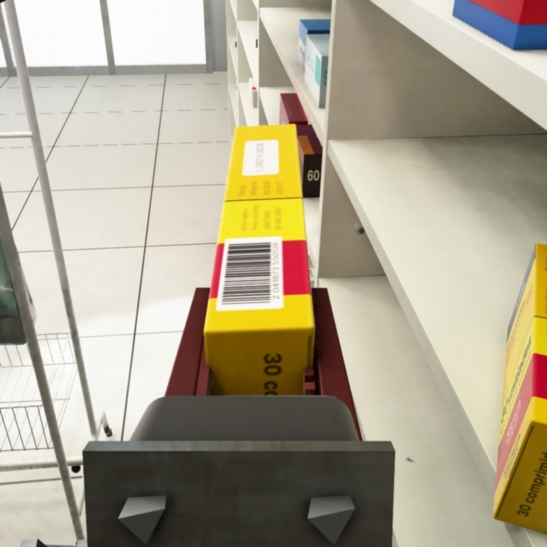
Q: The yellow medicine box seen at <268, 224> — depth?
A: 15.9 cm
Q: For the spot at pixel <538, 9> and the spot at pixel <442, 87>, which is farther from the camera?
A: The spot at pixel <442, 87>
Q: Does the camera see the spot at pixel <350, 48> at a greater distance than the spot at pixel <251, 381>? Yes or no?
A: Yes
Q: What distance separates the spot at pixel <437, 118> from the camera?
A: 53.8 cm
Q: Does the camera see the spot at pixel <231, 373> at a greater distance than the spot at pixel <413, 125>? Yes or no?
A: No
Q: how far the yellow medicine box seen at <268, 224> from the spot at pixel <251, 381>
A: 4.6 cm
